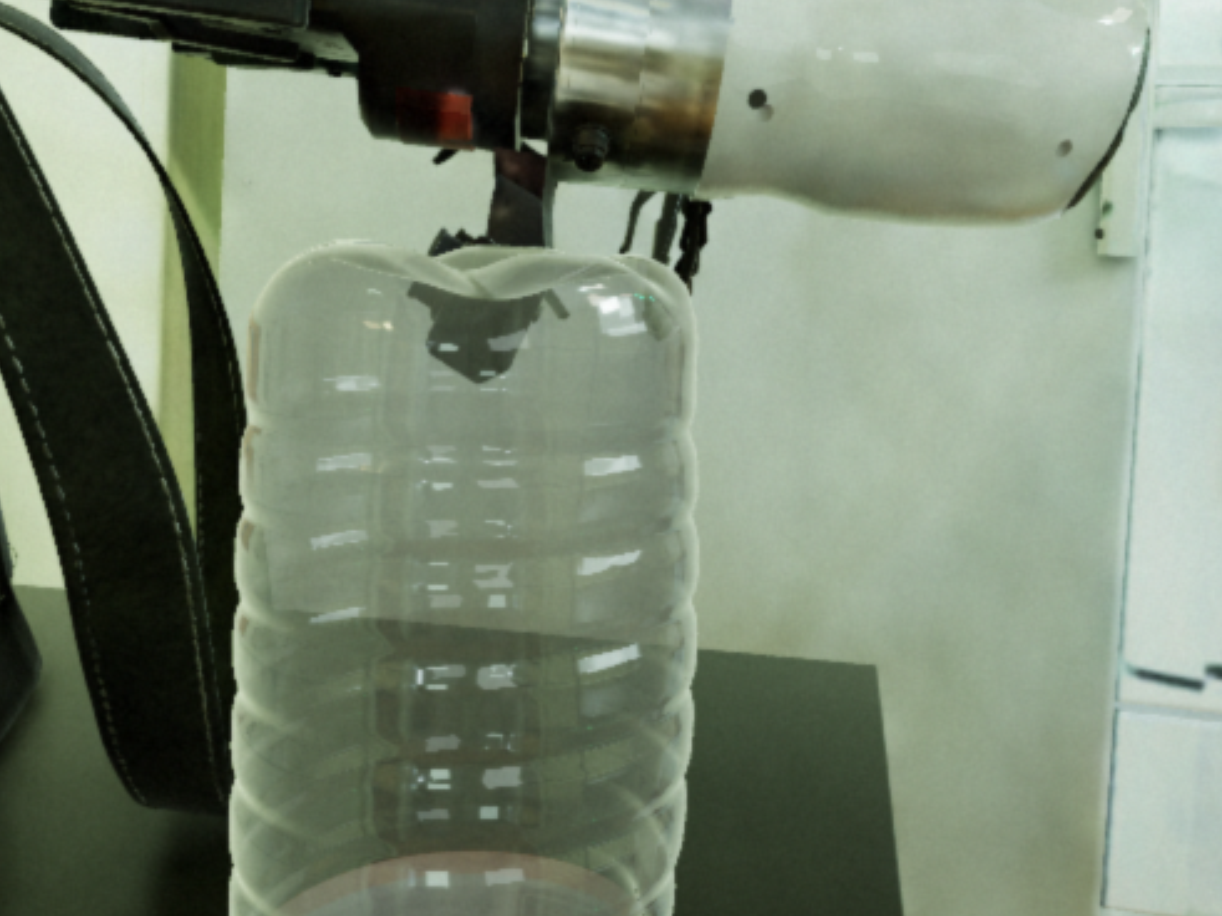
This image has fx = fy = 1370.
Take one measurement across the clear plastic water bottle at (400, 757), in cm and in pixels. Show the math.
True span ≈ 5.7 cm
Endpoints: (231, 753), (686, 766)
Apparent span = √((686 − 231)² + (766 − 753)²) = 455 px
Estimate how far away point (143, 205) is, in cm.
108.9
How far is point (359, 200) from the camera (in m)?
1.078
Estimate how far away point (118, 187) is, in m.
1.050
